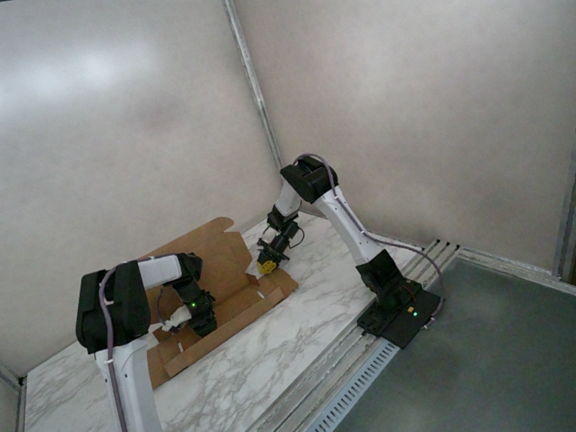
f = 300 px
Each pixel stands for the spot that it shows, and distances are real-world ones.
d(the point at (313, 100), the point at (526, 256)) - 799 mm.
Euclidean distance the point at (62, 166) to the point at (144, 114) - 304 mm.
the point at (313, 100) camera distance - 1076 mm.
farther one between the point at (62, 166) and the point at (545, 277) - The point at (62, 166).
